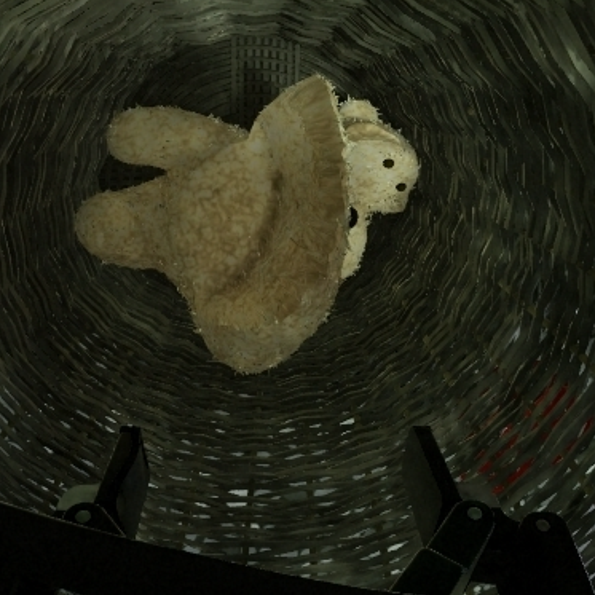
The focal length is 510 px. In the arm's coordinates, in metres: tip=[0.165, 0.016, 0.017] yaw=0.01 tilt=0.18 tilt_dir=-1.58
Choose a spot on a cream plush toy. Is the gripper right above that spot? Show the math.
Cream plush toy: at (227, 241)
Where the gripper would land: (273, 338)
Error right in the image: about -0.022 m
Error up in the image: about 0.022 m
Image right, in the arm's axes = (cos(yaw), sin(yaw)) = (cos(0.01), sin(0.01)) = (1.000, 0.010)
Image up, in the arm's axes = (-sin(yaw), cos(yaw)) = (-0.010, 1.000)
Move = error right * image right + error up * image up = -0.022 * (1.000, 0.010) + 0.022 * (-0.010, 1.000) = (-0.022, 0.022) m
New position = tip + move = (0.165, 0.016) + (-0.022, 0.022) = (0.143, 0.038) m
Distance to move = sqrt((-0.022)^2 + 0.022^2) = 0.031 m
Lined up (within 0.02 m)? 0.031 >= 0.02, so no
